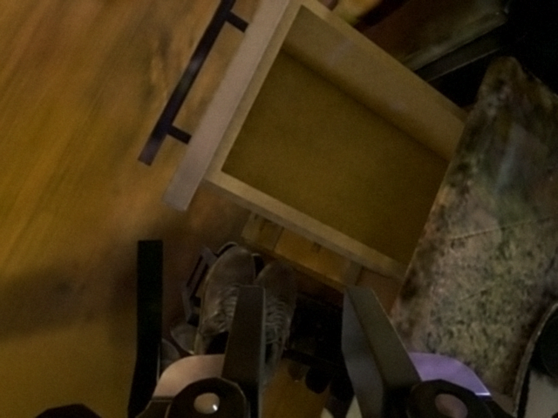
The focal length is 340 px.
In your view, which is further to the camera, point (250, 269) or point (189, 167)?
point (250, 269)

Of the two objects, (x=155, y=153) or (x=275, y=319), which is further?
(x=275, y=319)

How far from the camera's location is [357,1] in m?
0.406

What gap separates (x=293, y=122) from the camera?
0.363 metres

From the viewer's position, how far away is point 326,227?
295 mm

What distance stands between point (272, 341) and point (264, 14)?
62.8cm

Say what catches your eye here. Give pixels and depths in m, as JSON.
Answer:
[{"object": "drawer", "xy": [280, 125], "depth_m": 0.359}]

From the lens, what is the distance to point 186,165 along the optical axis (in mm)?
240

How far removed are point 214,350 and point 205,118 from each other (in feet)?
2.035

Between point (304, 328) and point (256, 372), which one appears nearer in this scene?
point (256, 372)

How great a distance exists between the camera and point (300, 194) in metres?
0.368

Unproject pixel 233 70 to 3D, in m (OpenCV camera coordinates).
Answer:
(-0.034, -0.102, 0.249)

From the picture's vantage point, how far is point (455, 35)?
1.036ft

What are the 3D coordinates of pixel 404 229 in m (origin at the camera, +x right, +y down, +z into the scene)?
(0.154, 0.025, 0.413)

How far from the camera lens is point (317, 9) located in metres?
0.287

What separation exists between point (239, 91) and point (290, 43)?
127 mm

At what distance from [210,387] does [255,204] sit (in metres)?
0.223

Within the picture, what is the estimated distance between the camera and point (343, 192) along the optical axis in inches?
15.15
